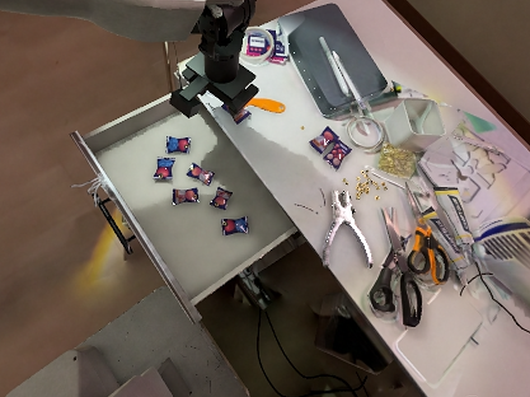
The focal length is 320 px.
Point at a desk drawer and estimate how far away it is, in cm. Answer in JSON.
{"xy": [142, 131], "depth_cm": 75.0}
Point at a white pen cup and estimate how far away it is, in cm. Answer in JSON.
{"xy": [406, 126], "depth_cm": 65.8}
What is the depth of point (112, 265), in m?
1.254
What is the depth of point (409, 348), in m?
0.579
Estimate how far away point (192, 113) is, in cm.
51.0
